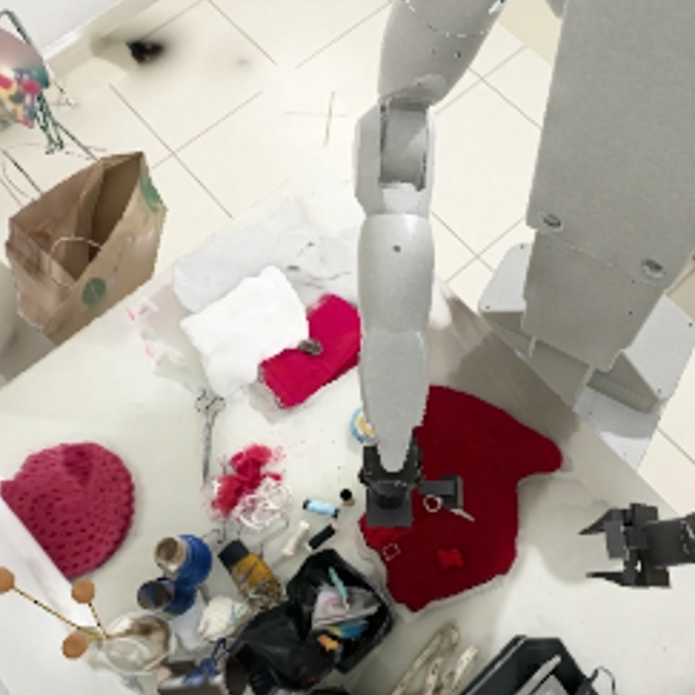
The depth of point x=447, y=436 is 1.35m.
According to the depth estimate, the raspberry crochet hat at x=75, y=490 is 1.39m from the camera.
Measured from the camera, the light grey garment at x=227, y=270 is 1.46m away.
